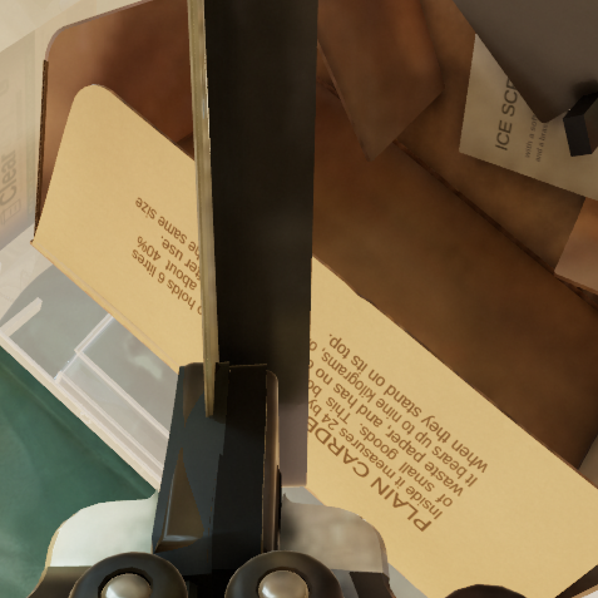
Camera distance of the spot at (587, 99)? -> 417 millimeters
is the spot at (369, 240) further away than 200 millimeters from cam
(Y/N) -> Y
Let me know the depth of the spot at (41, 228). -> 402 millimeters
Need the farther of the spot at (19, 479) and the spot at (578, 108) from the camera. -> The spot at (19, 479)
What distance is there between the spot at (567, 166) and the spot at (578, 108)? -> 54 millimeters
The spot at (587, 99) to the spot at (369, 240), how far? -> 128 millimeters
